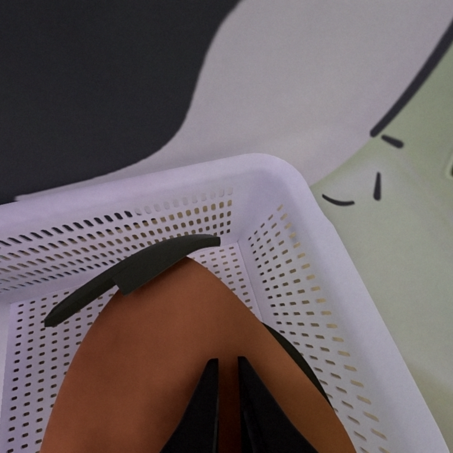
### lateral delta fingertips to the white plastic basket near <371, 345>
Right by 8 cm.

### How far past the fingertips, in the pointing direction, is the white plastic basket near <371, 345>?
~3 cm.

